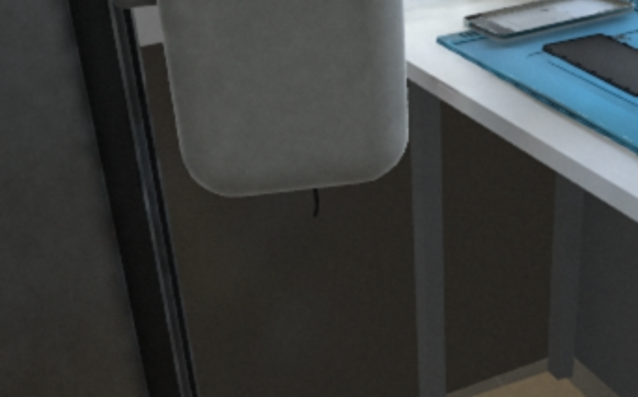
<question>distance the black phone screen at (622, 62) and point (110, 232)</question>
<answer>57.1 centimeters</answer>
<question>distance point (375, 71) and point (12, 258)</question>
<answer>18.1 centimeters</answer>
<question>distance point (351, 56) and point (239, 62)</question>
<answer>4.2 centimeters</answer>
<question>distance point (308, 144) and point (288, 28)</question>
<answer>4.7 centimeters</answer>
<question>Would you say point (239, 62) lies more than 20 centimeters from where the camera is?</question>
<answer>yes</answer>
<question>Compare the depth of point (288, 28) and point (12, 258). Which is farther?</question>
<answer>point (12, 258)</answer>
